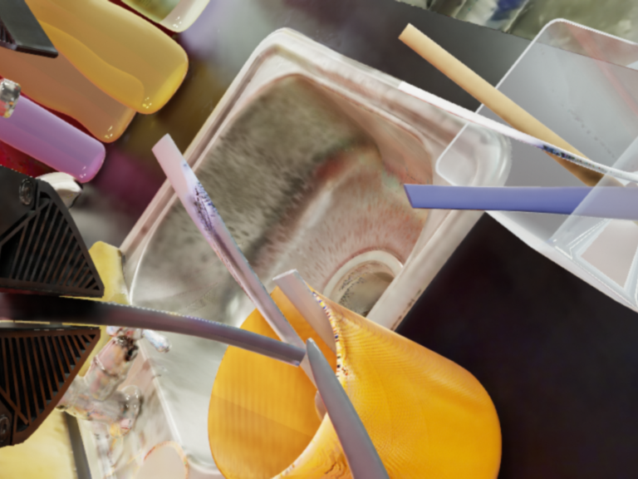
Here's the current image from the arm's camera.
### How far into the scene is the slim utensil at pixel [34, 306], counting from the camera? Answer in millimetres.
195

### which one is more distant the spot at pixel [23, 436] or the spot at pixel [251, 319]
spot at pixel [251, 319]

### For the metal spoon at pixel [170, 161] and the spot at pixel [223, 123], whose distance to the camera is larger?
spot at pixel [223, 123]

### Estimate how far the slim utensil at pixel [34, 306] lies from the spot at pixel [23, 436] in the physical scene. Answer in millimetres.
48

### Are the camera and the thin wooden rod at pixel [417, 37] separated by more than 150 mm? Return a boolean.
true

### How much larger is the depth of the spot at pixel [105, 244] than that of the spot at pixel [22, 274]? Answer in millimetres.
533

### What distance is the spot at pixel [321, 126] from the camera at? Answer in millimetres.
689

